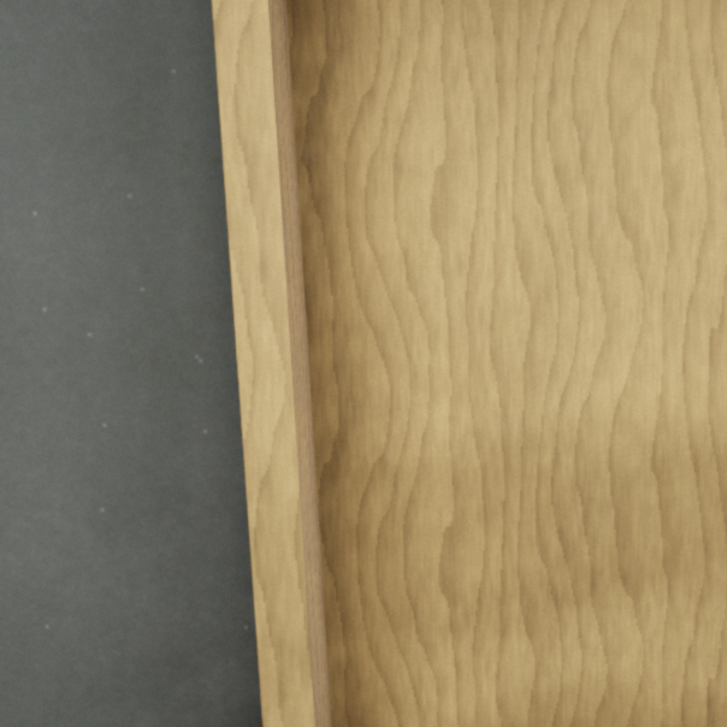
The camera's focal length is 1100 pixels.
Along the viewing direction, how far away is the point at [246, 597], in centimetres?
~20 cm

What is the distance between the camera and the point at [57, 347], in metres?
~0.20 m

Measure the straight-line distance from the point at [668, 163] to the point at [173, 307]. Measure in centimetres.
~9 cm

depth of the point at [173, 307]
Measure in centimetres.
~20 cm

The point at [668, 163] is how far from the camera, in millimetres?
~191 mm

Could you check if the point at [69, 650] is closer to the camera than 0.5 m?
yes

